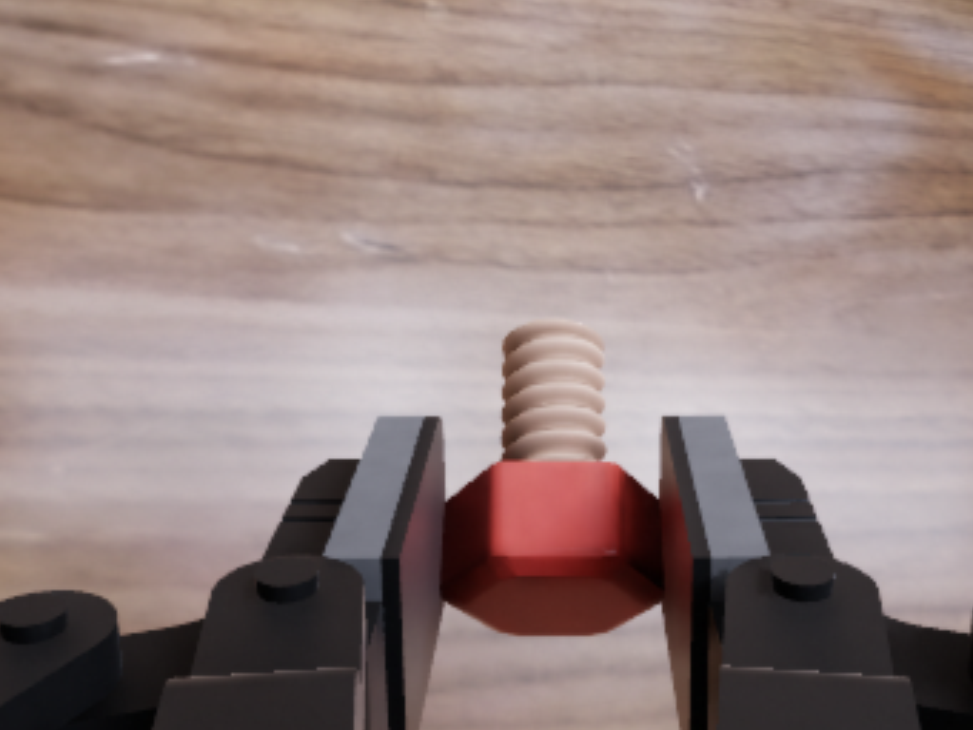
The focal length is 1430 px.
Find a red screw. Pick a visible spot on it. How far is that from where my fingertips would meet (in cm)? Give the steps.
Where the fingertips would meet: pixel (551, 524), depth ≈ 15.2 cm
Red screw: pixel (552, 557), depth ≈ 14.4 cm
Ahead = object depth - fingertip depth = 14.4 - 15.2 = -0.8 cm
Right of the fingertips ≈ 0.0 cm
Down from the fingertips ≈ 0.2 cm
Total distance = √(ahead² + right² + down²) = √((-0.8)² + 0.0² + 0.2²) = 0.8 cm
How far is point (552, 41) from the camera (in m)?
0.280
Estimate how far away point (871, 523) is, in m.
0.268
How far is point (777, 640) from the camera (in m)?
0.105
